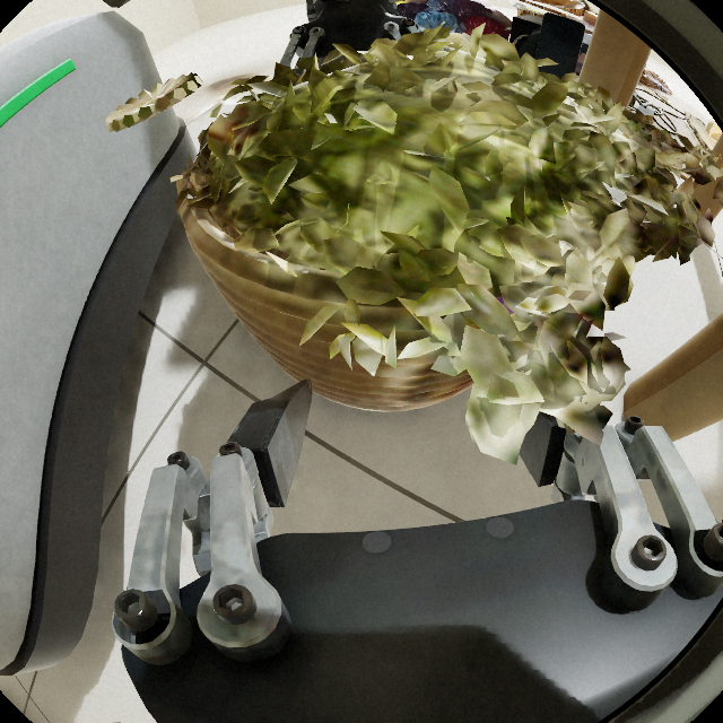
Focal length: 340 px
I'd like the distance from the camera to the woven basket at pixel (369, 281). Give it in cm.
6.7 cm
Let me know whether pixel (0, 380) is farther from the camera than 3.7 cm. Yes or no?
Yes
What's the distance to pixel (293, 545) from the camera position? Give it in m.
0.048 m
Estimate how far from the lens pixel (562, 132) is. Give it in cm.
7.7 cm
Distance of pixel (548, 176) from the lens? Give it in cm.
7.1 cm
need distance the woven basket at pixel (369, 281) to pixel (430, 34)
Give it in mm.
87 mm
